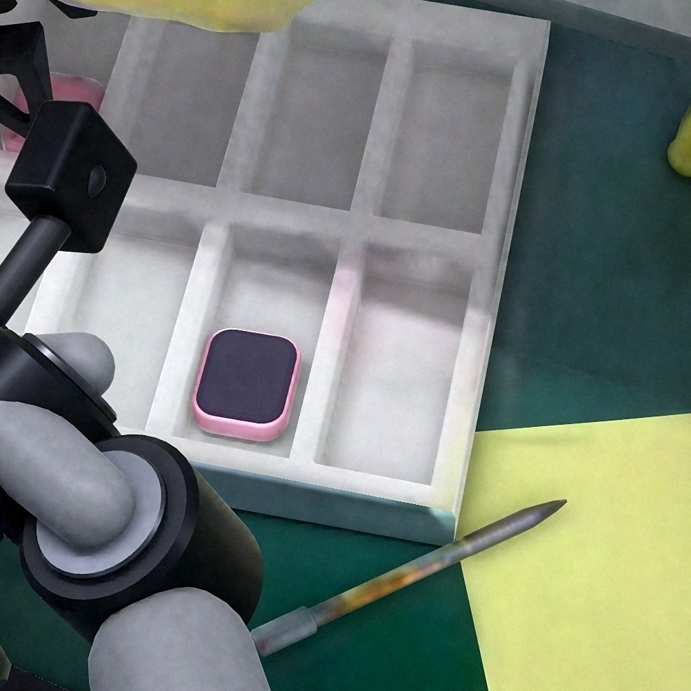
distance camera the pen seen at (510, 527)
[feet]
3.9ft.
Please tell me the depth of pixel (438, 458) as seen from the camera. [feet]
3.9ft.
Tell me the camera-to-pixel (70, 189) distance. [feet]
3.3ft.
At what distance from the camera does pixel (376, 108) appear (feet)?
4.3ft.
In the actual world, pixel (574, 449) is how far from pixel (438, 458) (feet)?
0.2ft.
